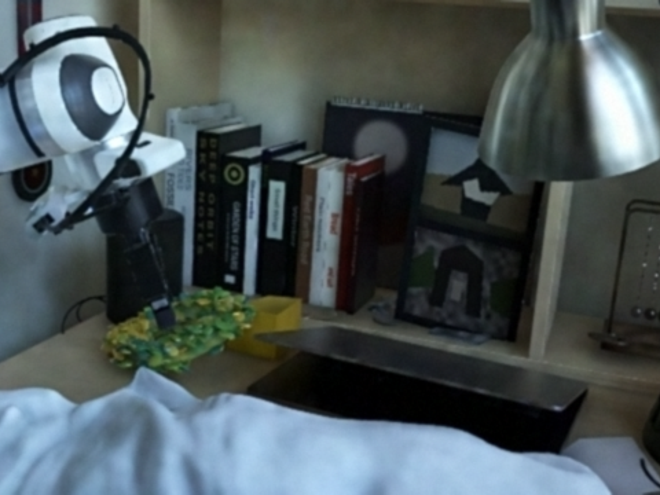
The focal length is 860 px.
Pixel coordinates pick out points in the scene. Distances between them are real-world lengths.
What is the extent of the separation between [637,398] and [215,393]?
52.5 cm

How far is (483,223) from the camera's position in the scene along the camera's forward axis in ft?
3.902

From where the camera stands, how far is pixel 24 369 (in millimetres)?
1041

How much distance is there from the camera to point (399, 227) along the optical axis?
138.9 centimetres

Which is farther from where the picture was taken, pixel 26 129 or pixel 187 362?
pixel 187 362

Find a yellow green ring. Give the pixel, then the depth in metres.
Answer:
(136,349), 1.025 metres

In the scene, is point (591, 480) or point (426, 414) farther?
point (426, 414)

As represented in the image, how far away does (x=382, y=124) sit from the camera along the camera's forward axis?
4.500 ft

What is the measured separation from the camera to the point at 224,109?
1.445 m

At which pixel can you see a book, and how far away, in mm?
[216, 140], 1279 mm

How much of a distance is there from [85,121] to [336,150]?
0.635 m

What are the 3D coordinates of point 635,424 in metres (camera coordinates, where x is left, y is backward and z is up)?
(-0.357, -1.010, -0.206)

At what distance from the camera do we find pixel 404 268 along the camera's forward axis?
4.027 feet

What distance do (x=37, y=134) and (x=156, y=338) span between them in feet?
1.391

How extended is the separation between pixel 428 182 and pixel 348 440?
777mm

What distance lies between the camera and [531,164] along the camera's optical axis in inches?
23.89

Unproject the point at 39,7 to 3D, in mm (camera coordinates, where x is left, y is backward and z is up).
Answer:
(396, -1175, 326)

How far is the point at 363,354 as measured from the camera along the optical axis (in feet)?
3.232

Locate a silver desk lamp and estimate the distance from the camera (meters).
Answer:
(609, 94), 0.584 meters

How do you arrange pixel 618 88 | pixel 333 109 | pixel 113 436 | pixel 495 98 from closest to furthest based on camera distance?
pixel 113 436, pixel 618 88, pixel 495 98, pixel 333 109
